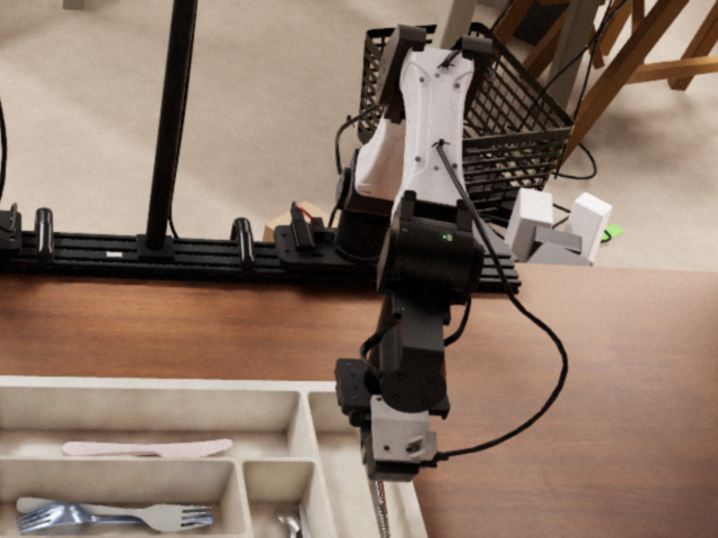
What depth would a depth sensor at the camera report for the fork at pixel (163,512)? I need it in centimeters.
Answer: The camera's distance to the fork at pixel (163,512) comes out to 155 centimeters.
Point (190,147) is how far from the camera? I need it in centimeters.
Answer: Point (190,147) appears at a camera distance of 341 centimeters.
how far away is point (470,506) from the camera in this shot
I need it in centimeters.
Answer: From the lens, point (470,506) is about 167 centimeters away.
